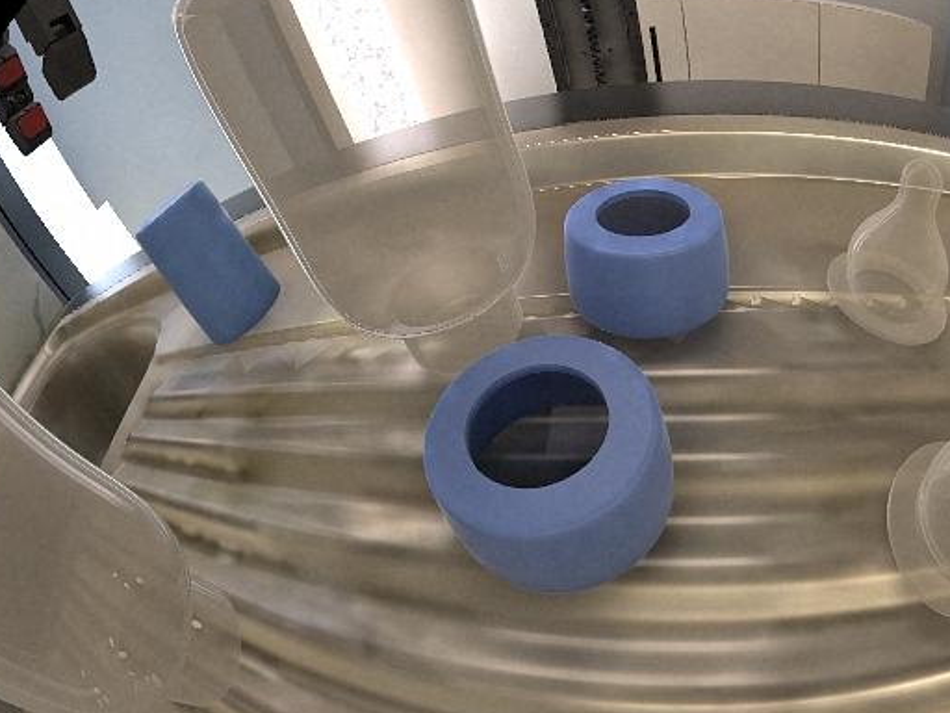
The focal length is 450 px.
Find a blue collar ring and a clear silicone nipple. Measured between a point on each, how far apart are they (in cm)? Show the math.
Blue collar ring: at (563, 439), depth ≈ 6.9 cm
Clear silicone nipple: at (906, 262), depth ≈ 7.7 cm
Gap in the image plane ≈ 9.1 cm
Depth gap = 7.7 − 6.9 = 0.8 cm
Straight-line distance = √(gap in the image plane² + depth gap²) = √(9.1² + 0.8²) = 9.1 cm
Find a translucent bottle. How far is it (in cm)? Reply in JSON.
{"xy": [397, 151], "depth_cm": 6.0}
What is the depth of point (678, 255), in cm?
9.0
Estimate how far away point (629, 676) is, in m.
0.07
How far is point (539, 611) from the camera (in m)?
0.08
